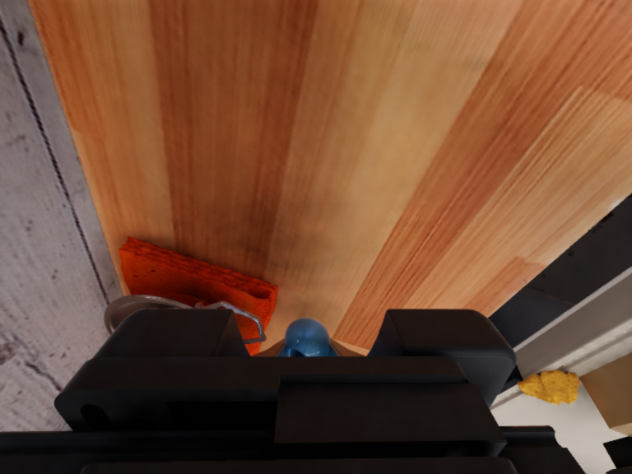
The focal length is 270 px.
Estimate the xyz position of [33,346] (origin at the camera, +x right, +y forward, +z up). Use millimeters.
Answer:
(-168, 159, -65)

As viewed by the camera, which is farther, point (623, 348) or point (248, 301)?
point (623, 348)

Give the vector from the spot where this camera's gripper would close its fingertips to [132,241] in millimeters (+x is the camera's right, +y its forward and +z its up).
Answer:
(-117, 23, 60)

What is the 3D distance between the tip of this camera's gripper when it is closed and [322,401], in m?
0.127

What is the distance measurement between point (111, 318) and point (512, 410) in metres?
0.384

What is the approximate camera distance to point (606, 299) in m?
0.204

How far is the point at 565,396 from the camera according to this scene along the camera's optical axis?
0.223 meters

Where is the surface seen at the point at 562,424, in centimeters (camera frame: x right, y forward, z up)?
(26.1, 28.3, -19.9)

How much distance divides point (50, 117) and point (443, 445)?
193 mm

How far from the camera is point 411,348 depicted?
0.044 metres

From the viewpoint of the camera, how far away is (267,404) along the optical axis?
4.2 cm

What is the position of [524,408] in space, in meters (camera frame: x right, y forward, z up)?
(0.217, 0.278, -0.179)

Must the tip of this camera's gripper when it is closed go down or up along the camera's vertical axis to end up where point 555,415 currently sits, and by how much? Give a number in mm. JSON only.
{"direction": "down", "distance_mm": 122}

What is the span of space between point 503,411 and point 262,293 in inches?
11.90

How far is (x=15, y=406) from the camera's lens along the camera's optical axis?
159mm

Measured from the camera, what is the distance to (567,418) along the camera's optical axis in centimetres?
27.5

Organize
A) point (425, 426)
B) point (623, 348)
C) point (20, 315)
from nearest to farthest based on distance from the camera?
1. point (425, 426)
2. point (20, 315)
3. point (623, 348)

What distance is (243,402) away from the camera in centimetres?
4.2

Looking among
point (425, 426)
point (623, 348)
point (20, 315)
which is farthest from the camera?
point (623, 348)

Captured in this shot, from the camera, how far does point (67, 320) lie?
178 mm

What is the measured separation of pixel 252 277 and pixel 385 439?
158 millimetres

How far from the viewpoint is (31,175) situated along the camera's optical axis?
0.129m

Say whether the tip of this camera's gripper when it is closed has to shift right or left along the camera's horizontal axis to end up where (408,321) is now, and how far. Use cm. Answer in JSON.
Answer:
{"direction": "right", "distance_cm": 2.3}

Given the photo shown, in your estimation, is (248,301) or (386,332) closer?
(386,332)

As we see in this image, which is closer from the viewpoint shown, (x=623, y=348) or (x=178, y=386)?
(x=178, y=386)

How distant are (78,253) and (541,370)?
1.226ft
